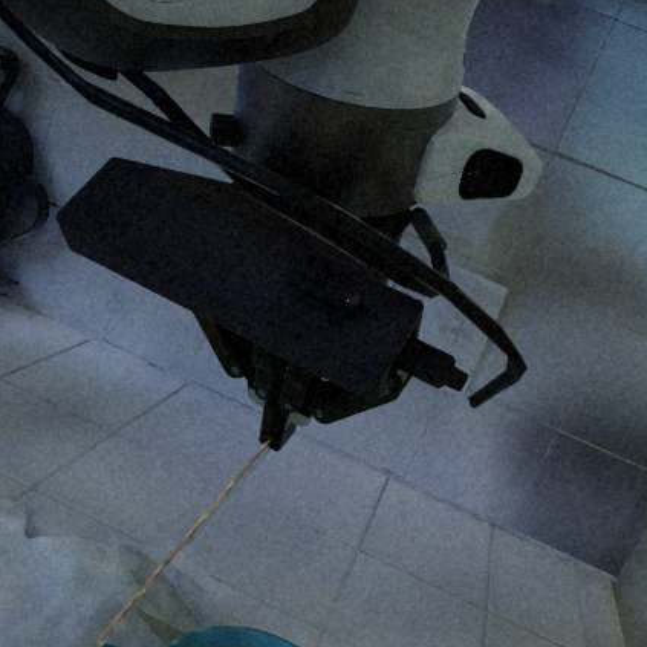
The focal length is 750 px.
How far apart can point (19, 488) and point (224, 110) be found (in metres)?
0.38

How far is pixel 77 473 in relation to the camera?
0.56m

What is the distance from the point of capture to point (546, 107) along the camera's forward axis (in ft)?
2.08

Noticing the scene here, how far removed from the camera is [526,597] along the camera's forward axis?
2.031ft

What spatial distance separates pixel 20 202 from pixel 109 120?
0.418 feet

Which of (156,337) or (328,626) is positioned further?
(156,337)

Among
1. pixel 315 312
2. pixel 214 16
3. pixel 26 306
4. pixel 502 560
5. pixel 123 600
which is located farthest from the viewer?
pixel 26 306

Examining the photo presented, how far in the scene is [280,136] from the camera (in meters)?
0.28

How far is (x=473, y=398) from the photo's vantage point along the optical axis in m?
0.25

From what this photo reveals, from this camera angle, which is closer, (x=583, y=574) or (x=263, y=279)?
(x=263, y=279)

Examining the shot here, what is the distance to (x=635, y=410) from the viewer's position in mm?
665

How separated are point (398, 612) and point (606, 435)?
27.1 centimetres

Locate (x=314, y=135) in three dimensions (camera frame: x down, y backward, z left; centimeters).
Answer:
(-6.8, -27.6, 0.3)

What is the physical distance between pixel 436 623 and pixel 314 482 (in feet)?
0.58

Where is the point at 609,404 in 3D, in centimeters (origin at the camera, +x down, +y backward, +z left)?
(7.4, -67.0, -26.1)

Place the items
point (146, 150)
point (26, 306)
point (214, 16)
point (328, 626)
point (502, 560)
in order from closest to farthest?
1. point (214, 16)
2. point (328, 626)
3. point (502, 560)
4. point (146, 150)
5. point (26, 306)

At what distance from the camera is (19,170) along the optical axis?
0.74 meters

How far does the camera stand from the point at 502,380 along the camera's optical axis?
0.23 m

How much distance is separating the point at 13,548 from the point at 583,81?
1.791 ft

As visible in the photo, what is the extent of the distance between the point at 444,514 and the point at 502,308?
204 millimetres

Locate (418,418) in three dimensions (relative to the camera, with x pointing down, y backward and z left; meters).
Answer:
(0.092, -0.718, -0.092)

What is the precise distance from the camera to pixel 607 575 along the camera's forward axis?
0.70 metres
